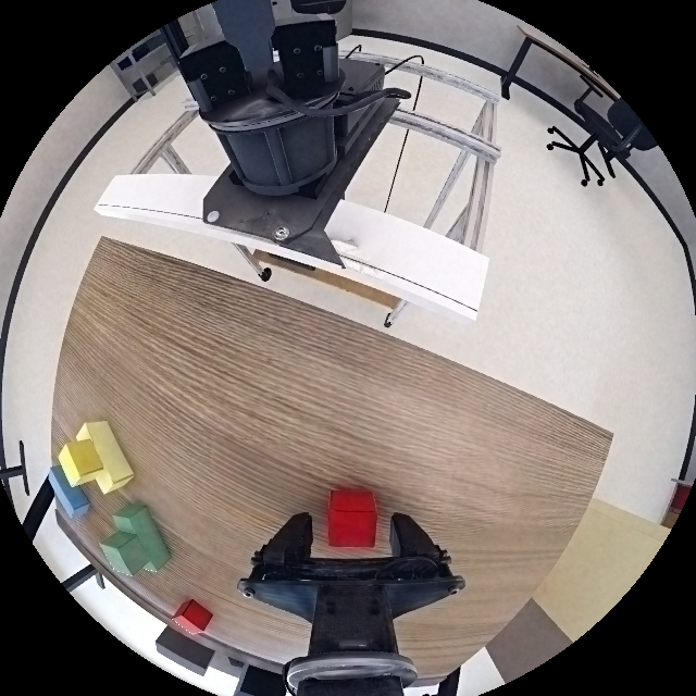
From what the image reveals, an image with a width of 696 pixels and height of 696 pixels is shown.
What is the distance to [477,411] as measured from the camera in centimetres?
16.4

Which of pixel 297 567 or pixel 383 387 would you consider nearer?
pixel 297 567

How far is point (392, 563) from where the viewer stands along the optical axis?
0.082 metres

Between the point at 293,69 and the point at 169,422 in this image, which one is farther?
the point at 169,422

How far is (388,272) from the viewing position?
184 millimetres

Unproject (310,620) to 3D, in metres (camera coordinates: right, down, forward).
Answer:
(-0.017, 0.127, 0.069)

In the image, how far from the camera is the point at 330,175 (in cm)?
18.6

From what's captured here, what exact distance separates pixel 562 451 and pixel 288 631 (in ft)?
1.047

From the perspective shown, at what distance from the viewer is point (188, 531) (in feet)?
0.494

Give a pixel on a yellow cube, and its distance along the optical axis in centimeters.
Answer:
(82, 458), 10.9 centimeters

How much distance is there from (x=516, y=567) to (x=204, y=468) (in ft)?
0.992

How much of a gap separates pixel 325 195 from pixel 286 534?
239 millimetres

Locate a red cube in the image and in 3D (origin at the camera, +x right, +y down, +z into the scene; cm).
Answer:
(353, 508), at (0.4, 9.6, 13.2)

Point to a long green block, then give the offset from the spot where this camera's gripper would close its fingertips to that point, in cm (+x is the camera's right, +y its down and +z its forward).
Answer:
(143, 520), offset (-18.4, 3.8, 0.1)

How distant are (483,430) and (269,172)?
0.810ft

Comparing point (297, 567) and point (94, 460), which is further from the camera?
point (94, 460)

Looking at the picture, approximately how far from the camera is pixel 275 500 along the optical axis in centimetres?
15.6

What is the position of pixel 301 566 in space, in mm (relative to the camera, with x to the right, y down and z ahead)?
(-22, 106, 91)

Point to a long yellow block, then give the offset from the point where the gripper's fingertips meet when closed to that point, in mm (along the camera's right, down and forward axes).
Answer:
[112, 456], offset (-209, -20, 6)

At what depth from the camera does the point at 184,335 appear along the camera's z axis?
169 millimetres

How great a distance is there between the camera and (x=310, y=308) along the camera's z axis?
17.1cm
